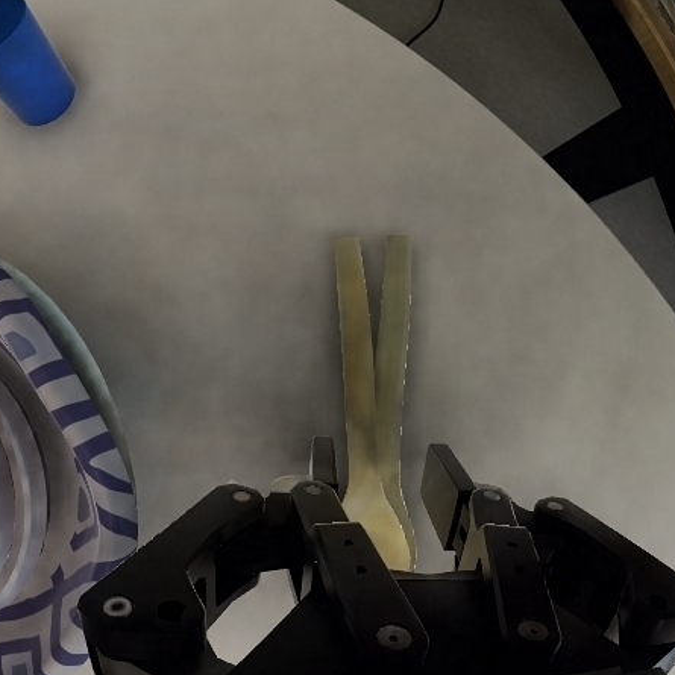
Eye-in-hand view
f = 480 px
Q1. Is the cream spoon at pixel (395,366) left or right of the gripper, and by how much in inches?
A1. Right 0.3 inches.

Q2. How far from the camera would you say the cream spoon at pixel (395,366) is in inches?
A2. 6.9 inches.

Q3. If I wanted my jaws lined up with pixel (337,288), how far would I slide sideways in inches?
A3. Left 0.6 inches.

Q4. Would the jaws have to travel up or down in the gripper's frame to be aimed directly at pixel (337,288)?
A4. Up.

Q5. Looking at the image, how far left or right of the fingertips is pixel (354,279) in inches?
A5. Left 0.3 inches.

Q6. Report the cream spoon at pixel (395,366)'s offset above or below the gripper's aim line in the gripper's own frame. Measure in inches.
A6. Up 1.3 inches.

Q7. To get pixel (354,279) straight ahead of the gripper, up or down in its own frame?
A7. Up.

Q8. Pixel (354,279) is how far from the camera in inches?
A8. 6.9 inches.

